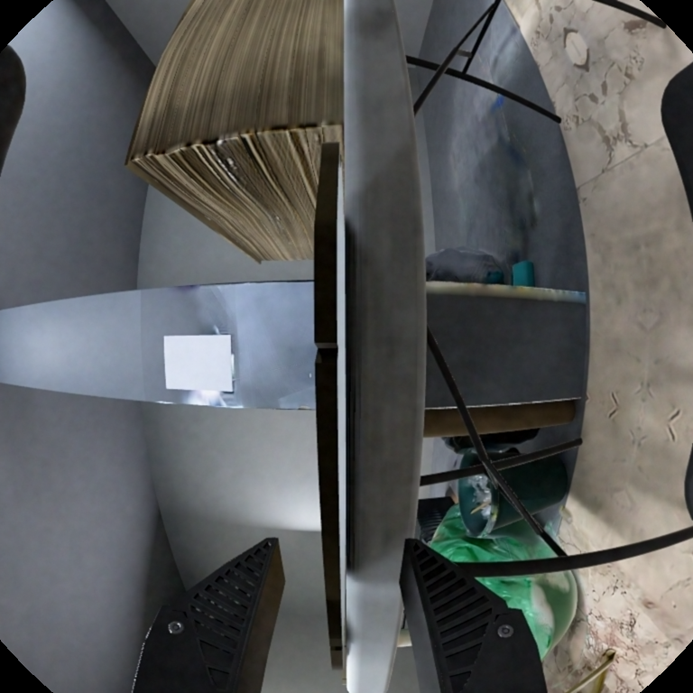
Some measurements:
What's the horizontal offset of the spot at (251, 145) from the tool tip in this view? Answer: Left by 0.08 m.
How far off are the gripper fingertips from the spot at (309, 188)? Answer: Roughly 0.36 m.
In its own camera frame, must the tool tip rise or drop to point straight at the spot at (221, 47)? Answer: Up.
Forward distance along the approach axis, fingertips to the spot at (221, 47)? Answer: Roughly 0.15 m.
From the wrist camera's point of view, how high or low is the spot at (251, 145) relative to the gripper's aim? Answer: Up by 0.24 m.
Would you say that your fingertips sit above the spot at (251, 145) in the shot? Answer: No.
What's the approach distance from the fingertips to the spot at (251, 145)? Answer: Roughly 0.16 m.
